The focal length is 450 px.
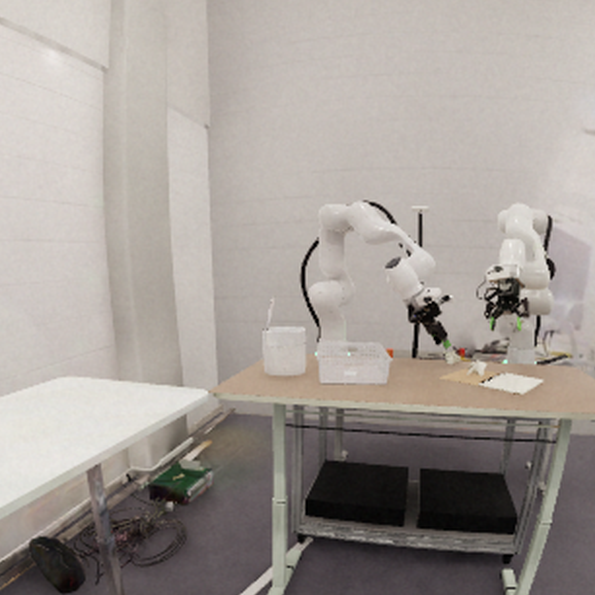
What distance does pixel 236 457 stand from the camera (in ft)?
9.211

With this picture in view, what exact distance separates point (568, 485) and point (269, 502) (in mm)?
1865

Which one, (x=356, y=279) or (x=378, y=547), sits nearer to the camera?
(x=378, y=547)

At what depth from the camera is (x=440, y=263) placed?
328.9 centimetres

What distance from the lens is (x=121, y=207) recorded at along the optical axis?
2.295 metres

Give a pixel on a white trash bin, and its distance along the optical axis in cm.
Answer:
[290,350], 133.7 cm

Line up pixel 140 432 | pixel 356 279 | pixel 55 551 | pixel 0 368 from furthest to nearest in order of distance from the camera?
pixel 356 279, pixel 0 368, pixel 55 551, pixel 140 432

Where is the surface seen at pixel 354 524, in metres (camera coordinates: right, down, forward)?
(0.275, 0.972, 1.759)

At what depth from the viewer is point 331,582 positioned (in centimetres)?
153.0

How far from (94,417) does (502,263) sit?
4.254 ft

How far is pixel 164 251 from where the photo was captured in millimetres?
2684

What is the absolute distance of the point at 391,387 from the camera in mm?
1198

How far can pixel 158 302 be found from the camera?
2.604 m

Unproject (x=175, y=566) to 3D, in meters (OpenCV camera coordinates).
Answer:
(-0.498, 1.137, 1.592)

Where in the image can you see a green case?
(183, 492)

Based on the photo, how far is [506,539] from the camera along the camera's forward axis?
61.90 inches

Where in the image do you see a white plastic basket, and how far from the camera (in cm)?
[331, 376], 123.3 cm

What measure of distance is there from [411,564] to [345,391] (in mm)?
1065

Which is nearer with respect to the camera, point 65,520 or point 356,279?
point 65,520

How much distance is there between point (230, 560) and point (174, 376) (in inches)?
53.91
